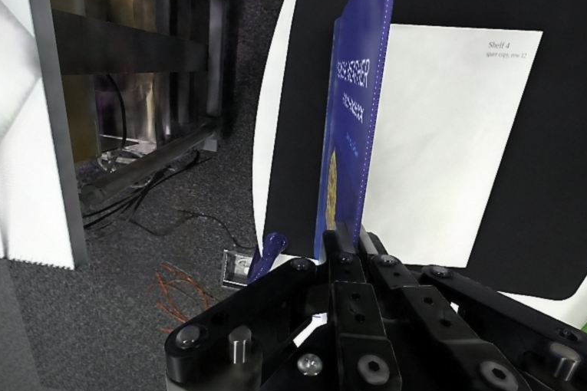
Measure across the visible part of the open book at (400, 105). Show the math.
True span: about 19.0 cm
Endpoints: (329, 82), (507, 140)
Span in the image = sqrt((507 - 329)^2 + (140 - 82)^2) = 187 px
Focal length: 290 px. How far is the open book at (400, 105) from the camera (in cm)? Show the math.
Distance = focal length * true span / span in the image = 290 * 19.0 / 187 = 29.5 cm
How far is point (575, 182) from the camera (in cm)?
33.9
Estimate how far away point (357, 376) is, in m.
0.058
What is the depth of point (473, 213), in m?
0.323
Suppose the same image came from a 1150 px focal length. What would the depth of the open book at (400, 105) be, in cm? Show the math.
Distance = focal length * true span / span in the image = 1150 * 19.0 / 187 = 116.8 cm
